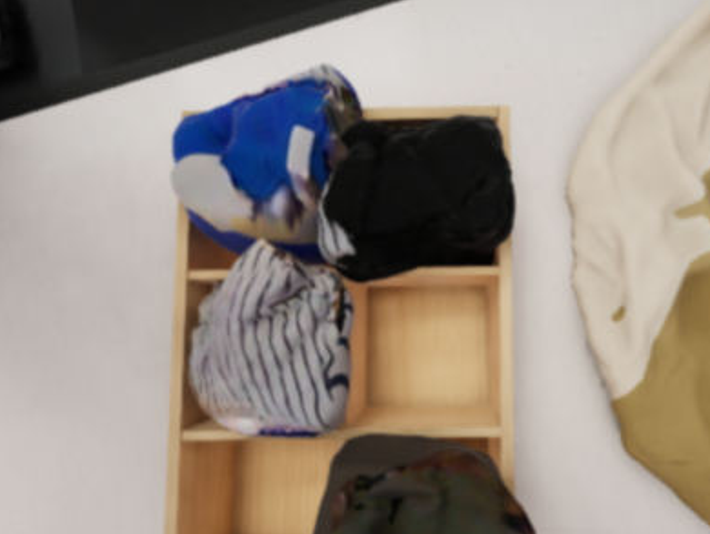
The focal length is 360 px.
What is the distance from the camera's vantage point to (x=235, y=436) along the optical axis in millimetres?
177

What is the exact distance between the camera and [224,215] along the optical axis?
17.9cm

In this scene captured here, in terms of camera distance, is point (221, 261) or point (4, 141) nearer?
point (221, 261)

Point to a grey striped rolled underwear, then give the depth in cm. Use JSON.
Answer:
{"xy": [284, 369], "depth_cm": 16.1}

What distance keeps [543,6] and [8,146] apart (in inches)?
14.00

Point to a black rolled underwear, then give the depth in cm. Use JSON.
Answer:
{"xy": [392, 172], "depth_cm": 16.0}

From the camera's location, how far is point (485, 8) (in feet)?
0.794

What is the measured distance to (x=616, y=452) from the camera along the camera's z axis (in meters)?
0.173

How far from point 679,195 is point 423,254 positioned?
14.9cm

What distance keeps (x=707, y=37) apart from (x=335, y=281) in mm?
260

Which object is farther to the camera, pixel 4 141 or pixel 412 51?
pixel 4 141

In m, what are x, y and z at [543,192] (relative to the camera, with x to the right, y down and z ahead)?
(0.122, -0.045, 0.211)

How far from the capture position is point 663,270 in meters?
0.165

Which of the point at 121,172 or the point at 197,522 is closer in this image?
the point at 197,522

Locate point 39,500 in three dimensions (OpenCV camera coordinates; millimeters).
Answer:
(-179, 144, 249)

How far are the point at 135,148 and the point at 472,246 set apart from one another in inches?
9.00

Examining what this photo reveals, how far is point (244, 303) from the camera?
16.1cm

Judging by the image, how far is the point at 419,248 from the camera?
0.162m

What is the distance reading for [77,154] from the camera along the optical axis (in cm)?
28.6
